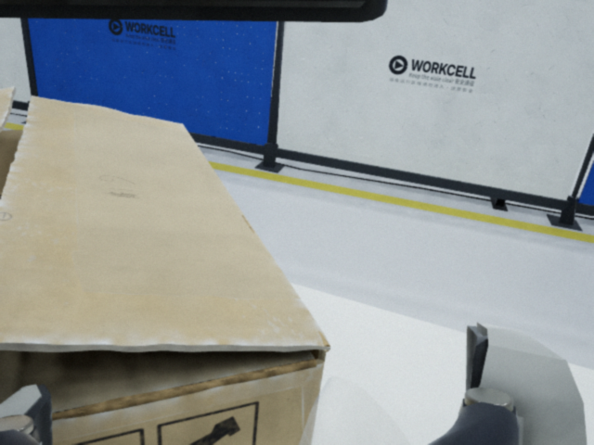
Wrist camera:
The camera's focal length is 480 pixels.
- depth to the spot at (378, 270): 172.5 centimeters.
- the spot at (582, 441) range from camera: 8.3 centimeters.
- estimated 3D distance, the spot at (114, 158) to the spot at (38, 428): 21.6 centimeters.
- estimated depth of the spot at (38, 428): 10.8 centimeters.
